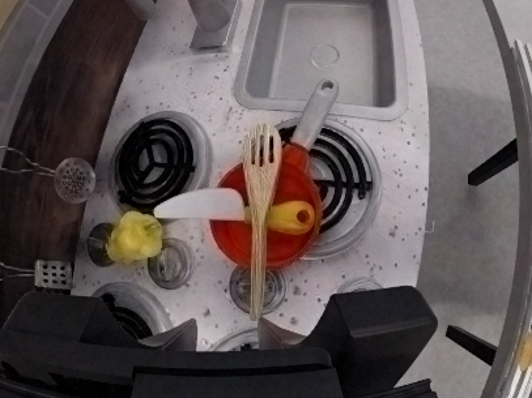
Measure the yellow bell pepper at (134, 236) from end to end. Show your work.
Actual size: about 4.8 cm
Edge pixels: (134, 210), (134, 259)
Apparent size = 259 - 210 = 49 px
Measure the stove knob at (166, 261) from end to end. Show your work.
Actual size: about 3.4 cm
Edge pixels: (166, 246), (166, 281)
Apparent size = 281 - 246 = 35 px
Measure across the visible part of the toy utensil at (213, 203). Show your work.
Actual size: about 6.9 cm
Edge pixels: (166, 200), (249, 206)
Apparent size = sqrt((249 - 166)^2 + (206 - 200)^2) = 83 px
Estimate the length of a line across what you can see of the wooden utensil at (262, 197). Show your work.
Actual size: about 14.0 cm
Edge pixels: (262, 122), (262, 299)
Apparent size = 299 - 122 = 177 px
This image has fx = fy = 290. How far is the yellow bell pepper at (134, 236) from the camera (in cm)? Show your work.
Depth = focal length * actual size / apparent size = 290 * 4.8 / 49 = 28.4 cm
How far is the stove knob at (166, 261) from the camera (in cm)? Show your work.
Depth = focal length * actual size / apparent size = 290 * 3.4 / 35 = 28.2 cm
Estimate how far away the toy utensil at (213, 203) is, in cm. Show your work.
Depth = focal length * actual size / apparent size = 290 * 6.9 / 83 = 24.1 cm
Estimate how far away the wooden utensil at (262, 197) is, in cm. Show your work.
Depth = focal length * actual size / apparent size = 290 * 14.0 / 177 = 22.9 cm
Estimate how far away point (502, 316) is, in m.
0.574
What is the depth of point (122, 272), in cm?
31.8
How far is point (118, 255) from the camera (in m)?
0.282
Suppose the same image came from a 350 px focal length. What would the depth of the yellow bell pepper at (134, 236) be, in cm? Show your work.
Depth = focal length * actual size / apparent size = 350 * 4.8 / 49 = 34.3 cm
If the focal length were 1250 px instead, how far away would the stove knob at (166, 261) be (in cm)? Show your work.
Depth = focal length * actual size / apparent size = 1250 * 3.4 / 35 = 121.4 cm
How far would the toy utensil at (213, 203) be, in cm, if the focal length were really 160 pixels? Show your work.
Depth = focal length * actual size / apparent size = 160 * 6.9 / 83 = 13.3 cm
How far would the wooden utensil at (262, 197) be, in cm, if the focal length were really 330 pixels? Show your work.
Depth = focal length * actual size / apparent size = 330 * 14.0 / 177 = 26.1 cm
